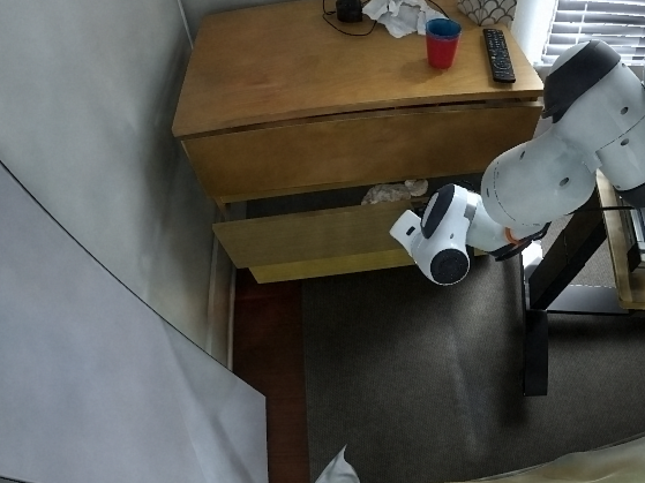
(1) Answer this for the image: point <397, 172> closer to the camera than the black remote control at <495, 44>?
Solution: No.
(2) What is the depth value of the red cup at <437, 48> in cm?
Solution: 85.8 centimeters.
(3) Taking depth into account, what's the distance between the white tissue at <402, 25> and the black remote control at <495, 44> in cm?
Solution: 23.4 centimeters.
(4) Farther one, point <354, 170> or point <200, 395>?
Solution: Point <354, 170>.
